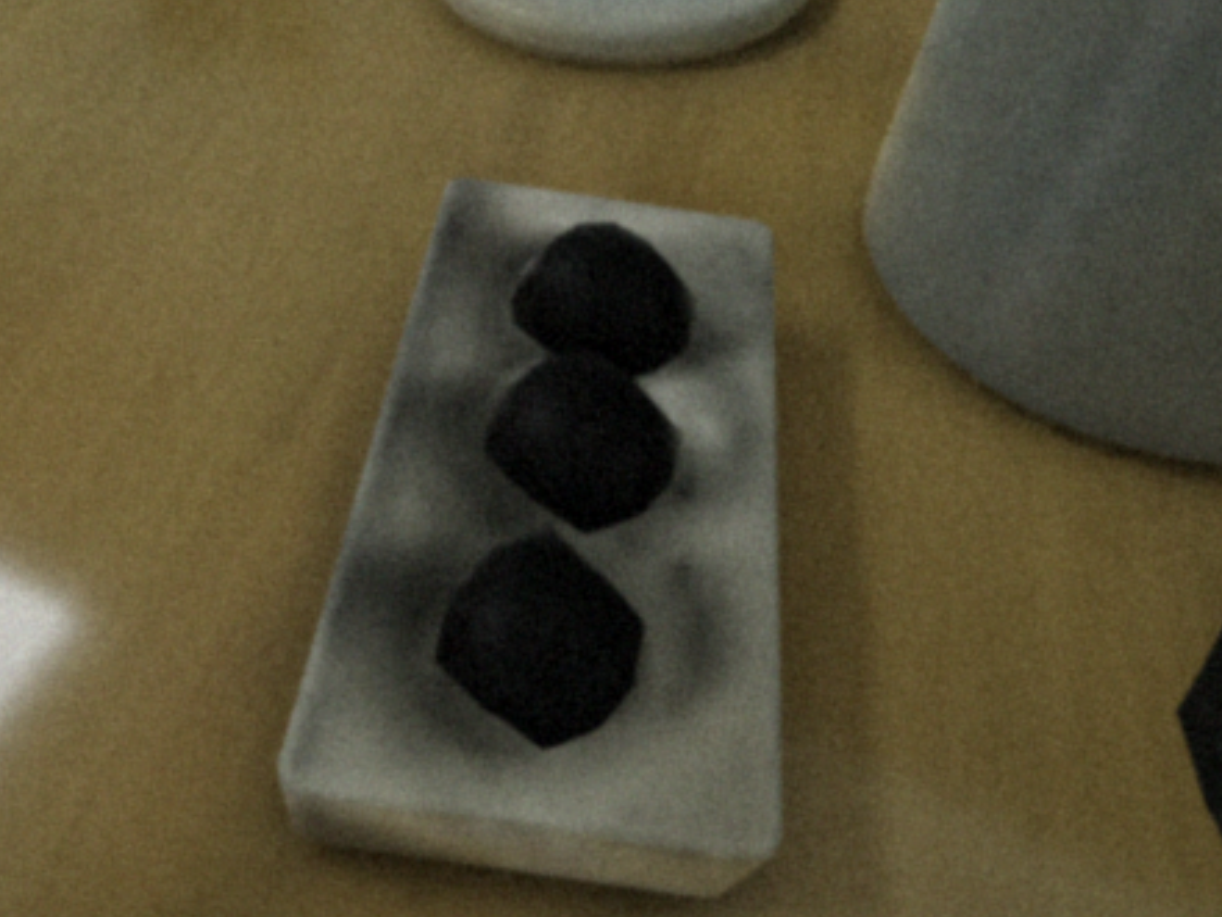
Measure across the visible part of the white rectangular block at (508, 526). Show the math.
Actual size ≈ 7.9 cm
Edge pixels: (353, 504), (777, 565)
Size in the image = √((777 − 353)² + (565 − 504)²) = 428 px
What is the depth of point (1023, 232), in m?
0.207
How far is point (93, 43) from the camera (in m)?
0.341
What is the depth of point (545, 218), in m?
0.233
